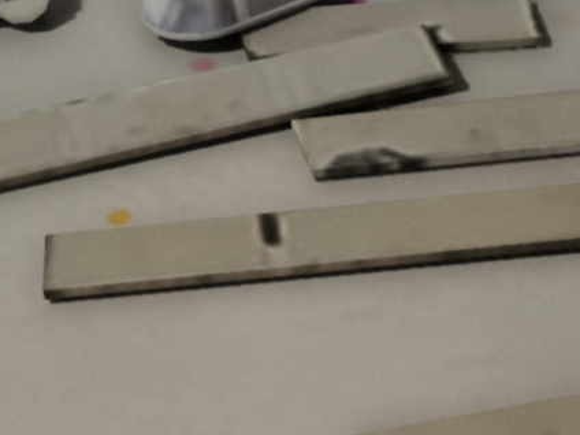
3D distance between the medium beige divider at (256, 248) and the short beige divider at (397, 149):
4.1 cm.
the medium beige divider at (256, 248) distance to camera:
33.8 cm.
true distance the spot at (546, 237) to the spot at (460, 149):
3.2 cm.
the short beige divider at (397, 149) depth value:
35.8 cm.
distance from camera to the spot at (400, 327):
32.6 cm.
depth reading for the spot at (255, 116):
36.7 cm.
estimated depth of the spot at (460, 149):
35.7 cm.
